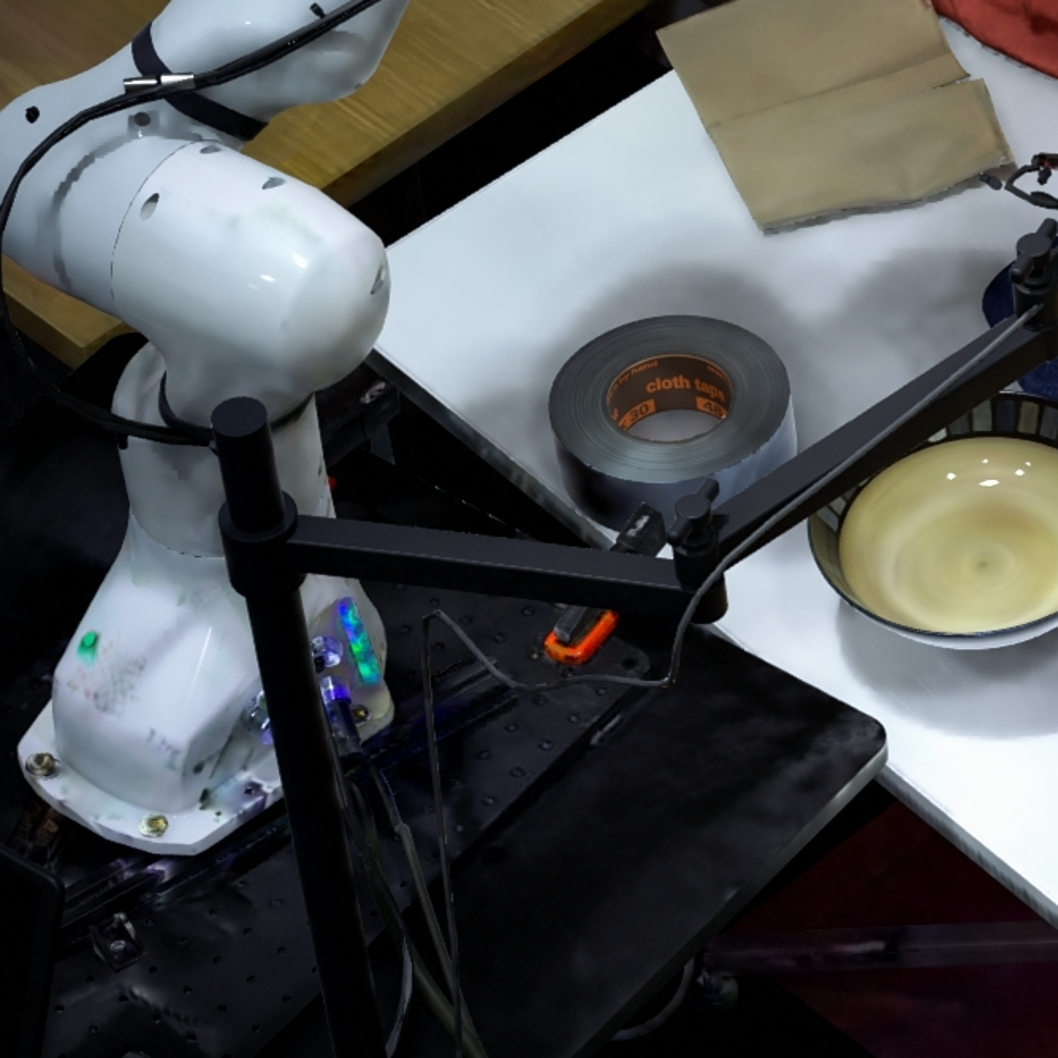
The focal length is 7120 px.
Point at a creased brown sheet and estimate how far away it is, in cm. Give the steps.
Location: (830, 78)
Opposite edges: (714, 145), (951, 50)
Size in the image = √((951 - 714)² + (145 - 50)²) = 255 px
Real size ≈ 17.0 cm
Distance = focal length · real size / size in the image = 7120 · 17.0 / 255 = 474.7 cm
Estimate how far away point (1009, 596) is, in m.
4.187
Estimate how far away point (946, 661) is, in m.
4.226
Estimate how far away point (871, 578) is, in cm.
420.1
